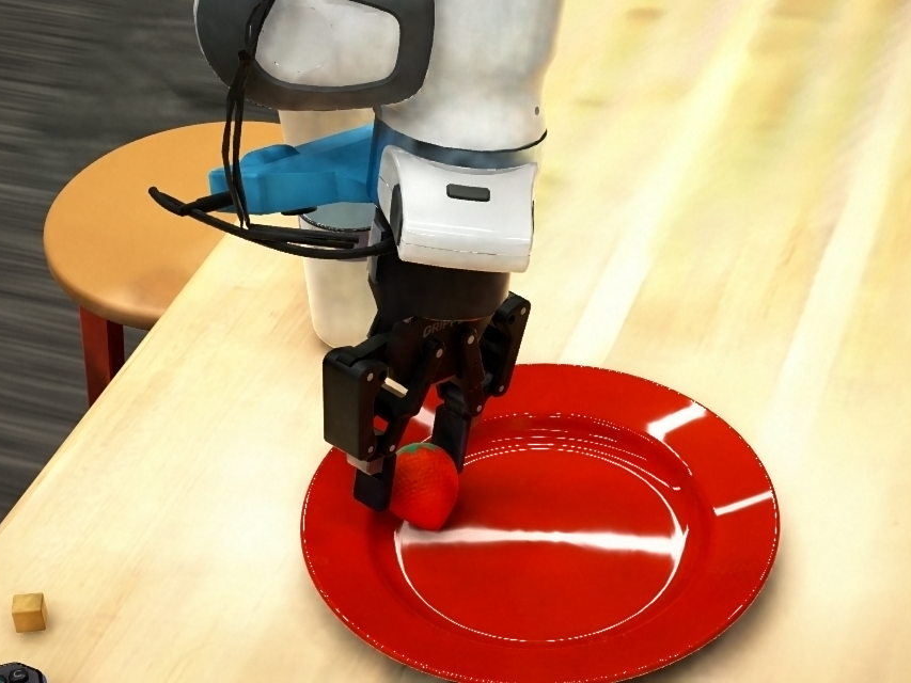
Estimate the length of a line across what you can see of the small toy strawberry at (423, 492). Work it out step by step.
True span ~ 4.6 cm
Edge pixels: (420, 527), (429, 444)
Span in the image = sqrt((429 - 420)**2 + (527 - 444)**2) = 83 px
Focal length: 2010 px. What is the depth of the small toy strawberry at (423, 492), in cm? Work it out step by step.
Distance from the camera = focal length * true span / span in the image = 2010 * 4.6 / 83 = 111.4 cm
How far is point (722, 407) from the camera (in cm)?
119.0
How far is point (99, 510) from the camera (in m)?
1.142
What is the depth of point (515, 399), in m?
1.176
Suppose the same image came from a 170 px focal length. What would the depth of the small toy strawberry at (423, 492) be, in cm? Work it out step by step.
Distance from the camera = focal length * true span / span in the image = 170 * 4.6 / 83 = 9.4 cm
